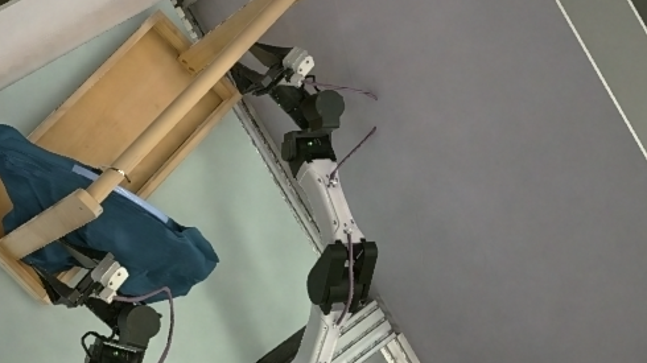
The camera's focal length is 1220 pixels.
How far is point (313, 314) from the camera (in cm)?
218.4
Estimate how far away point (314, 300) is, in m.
2.13
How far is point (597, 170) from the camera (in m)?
1.79
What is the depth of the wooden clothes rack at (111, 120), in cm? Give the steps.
Physical size ≈ 23.9 cm
Opposite edges: (101, 64), (190, 152)
Size in the image = √((190 − 101)² + (152 − 64)²) = 125 px
Depth = focal length × physical size ÷ size in the image = 1220 × 23.9 ÷ 125 = 233.3 cm
